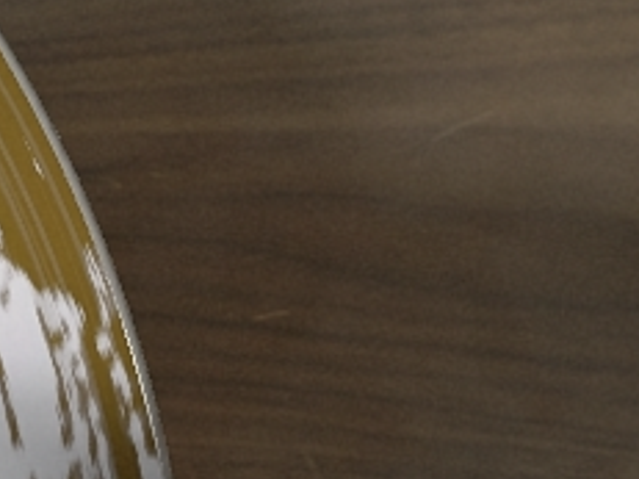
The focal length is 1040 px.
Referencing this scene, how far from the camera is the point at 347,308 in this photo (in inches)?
9.72

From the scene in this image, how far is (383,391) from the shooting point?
24.6cm

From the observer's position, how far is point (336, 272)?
0.811ft

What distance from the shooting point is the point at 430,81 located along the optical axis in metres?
0.24

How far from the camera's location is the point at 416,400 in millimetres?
244

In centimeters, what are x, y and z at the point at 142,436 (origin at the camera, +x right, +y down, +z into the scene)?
(-1.8, 2.0, 10.5)

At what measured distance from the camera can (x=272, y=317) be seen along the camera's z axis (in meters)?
0.25

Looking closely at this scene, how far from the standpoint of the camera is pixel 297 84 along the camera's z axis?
0.814ft

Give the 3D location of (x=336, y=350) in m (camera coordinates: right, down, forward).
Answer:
(0.003, 0.026, 0.247)

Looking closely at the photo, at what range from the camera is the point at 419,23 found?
0.796 ft

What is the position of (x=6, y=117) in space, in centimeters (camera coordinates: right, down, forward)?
(-3.3, -1.3, 10.9)

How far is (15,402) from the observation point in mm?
115
